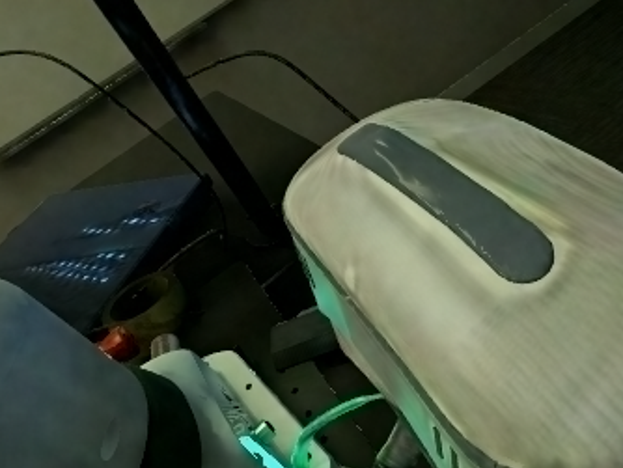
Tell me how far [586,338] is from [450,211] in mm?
47

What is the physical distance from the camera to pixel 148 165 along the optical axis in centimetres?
94.9

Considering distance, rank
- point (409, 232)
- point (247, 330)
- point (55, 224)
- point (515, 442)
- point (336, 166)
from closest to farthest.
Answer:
point (515, 442), point (409, 232), point (336, 166), point (247, 330), point (55, 224)

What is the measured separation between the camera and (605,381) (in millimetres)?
99

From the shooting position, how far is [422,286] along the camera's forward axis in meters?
0.125

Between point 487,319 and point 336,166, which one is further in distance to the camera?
point 336,166

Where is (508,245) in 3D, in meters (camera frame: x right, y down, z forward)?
(0.051, 0.003, 0.117)

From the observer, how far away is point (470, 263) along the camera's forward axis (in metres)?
0.120

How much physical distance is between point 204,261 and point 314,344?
9.99 inches

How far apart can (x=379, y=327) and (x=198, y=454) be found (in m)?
0.122

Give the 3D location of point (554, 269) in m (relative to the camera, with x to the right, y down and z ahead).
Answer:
(0.060, 0.009, 0.111)

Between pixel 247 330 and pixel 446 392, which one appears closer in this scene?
pixel 446 392

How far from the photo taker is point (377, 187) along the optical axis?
0.147 m

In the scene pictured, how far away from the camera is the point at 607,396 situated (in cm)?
9.7

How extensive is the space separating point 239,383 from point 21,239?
718mm

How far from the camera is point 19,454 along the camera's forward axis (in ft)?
0.431

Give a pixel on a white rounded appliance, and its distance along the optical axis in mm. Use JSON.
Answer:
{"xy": [523, 284], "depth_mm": 112}

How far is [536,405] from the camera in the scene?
3.98 inches
